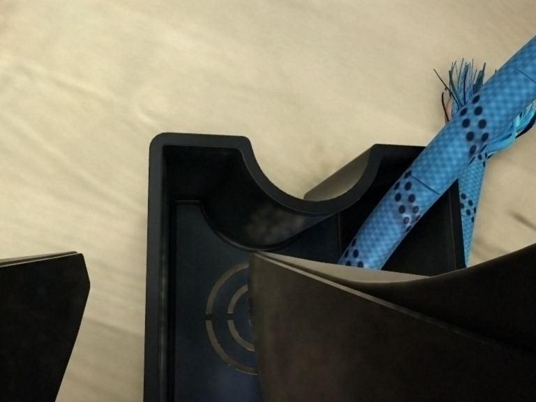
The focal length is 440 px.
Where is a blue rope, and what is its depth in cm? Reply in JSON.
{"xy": [488, 119], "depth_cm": 11.8}
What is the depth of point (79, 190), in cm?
17.3
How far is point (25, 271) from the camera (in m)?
0.07
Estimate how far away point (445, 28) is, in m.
0.21
